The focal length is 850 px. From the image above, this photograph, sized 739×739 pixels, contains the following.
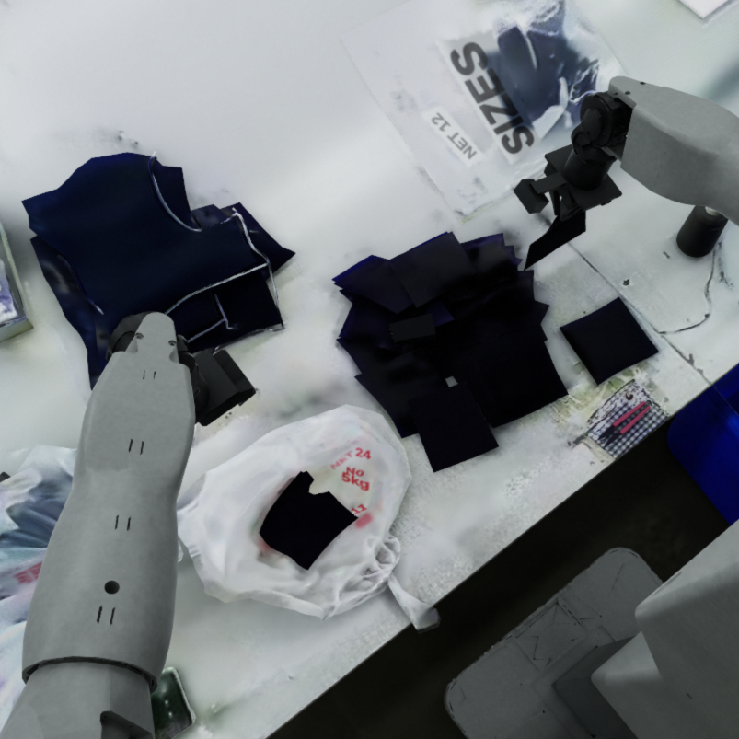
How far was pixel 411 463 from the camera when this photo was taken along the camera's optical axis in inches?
51.52

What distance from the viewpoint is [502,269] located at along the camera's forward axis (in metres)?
1.376

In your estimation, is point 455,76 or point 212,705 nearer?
point 212,705

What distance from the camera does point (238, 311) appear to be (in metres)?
1.375

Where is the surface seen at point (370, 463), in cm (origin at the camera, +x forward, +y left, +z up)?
(126.8, -0.2, -14.0)

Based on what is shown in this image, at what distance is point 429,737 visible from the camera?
185.9cm

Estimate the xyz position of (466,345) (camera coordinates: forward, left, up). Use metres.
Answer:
(1.367, -0.155, 0.038)

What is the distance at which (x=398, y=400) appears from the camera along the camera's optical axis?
133.5 cm

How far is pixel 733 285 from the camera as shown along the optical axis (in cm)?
138.7

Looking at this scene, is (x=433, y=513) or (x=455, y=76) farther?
(x=455, y=76)

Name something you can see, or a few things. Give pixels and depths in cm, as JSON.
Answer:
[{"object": "white plastic bag", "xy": [356, 574], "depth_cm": 120.8}, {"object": "dark fabric panel", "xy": [132, 224], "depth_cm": 140.2}]

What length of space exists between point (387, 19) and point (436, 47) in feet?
0.401

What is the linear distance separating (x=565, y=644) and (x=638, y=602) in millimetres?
172

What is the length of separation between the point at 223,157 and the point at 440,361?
55.1 centimetres

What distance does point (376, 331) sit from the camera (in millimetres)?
1358

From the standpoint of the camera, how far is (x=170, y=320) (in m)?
0.795

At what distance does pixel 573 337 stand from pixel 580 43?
0.569 m

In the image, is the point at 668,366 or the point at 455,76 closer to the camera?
the point at 668,366
